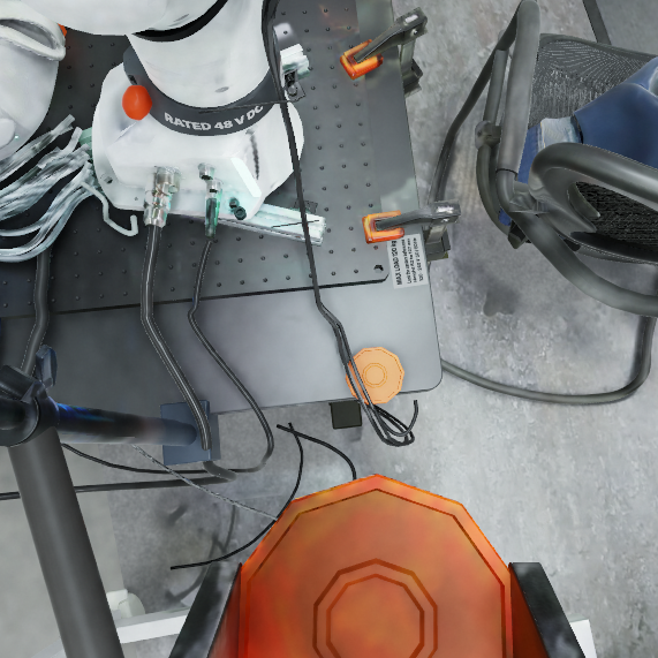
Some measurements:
Question: Say which is more distant from the camera: the looped grey cables seen at (10, 203) or the black chair seen at (609, 226).
1) the black chair
2) the looped grey cables
Answer: 1)

Question: How far off is the looped grey cables seen at (10, 203) from the white rounded shell seen at (13, 42)?
1) 8.4 cm
2) 15.5 cm
3) 28.9 cm
4) 53.7 cm
Answer: 2)

Question: Depth estimate for the white rounded shell seen at (13, 42), please.
1) 58.0 cm
2) 126.6 cm
3) 26.6 cm
Answer: 1)

